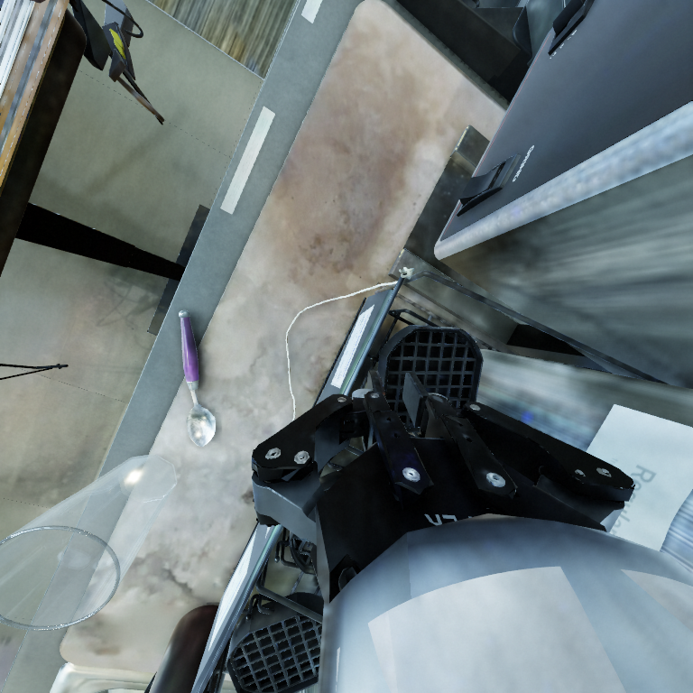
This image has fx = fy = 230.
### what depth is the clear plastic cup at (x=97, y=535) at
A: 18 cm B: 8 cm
A

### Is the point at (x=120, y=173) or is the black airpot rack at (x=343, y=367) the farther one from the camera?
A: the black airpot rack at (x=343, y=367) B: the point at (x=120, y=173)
B

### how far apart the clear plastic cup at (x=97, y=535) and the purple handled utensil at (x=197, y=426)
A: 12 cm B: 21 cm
A

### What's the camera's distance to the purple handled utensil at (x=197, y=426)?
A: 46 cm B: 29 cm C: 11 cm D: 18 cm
B

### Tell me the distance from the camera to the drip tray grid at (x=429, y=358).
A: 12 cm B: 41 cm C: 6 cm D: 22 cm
D

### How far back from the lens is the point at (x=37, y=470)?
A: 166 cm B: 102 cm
B

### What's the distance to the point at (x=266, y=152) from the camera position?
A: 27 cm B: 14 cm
A

